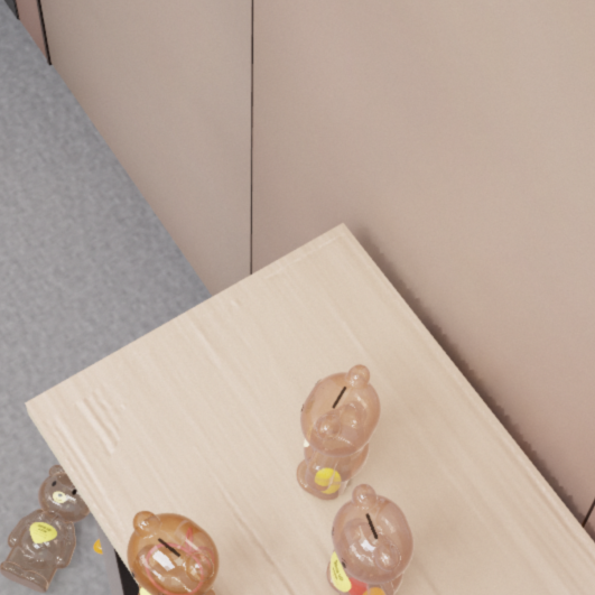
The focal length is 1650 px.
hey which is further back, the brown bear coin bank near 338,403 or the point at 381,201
The point at 381,201

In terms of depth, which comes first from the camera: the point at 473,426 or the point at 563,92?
The point at 563,92

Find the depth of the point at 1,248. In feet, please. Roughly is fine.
9 feet

